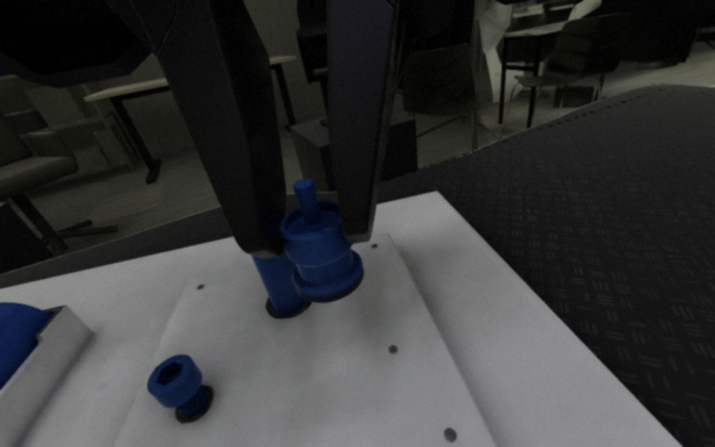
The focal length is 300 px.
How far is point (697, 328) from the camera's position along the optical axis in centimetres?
11.2

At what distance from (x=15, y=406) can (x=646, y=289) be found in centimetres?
25.0

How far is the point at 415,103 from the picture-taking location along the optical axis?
170.5 centimetres

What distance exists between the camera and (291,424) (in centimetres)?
9.1

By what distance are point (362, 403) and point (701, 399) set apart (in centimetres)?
10.5

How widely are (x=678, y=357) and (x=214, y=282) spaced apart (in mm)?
190

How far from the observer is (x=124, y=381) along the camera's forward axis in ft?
0.401

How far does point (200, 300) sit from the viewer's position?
5.63 inches

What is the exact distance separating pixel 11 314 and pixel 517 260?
22.5cm

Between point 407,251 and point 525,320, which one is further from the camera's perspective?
point 407,251

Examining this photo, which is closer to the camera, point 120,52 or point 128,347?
point 120,52

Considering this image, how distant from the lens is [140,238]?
232mm

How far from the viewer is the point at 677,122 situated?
0.267 meters

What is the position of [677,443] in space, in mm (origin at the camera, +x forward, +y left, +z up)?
(81, -85, -59)

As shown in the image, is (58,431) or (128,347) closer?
(58,431)

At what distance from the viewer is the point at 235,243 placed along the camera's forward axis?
0.197 m

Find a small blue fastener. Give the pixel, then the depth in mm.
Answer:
(169, 380), 94 mm

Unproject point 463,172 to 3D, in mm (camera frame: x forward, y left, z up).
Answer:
(247, -86, 41)
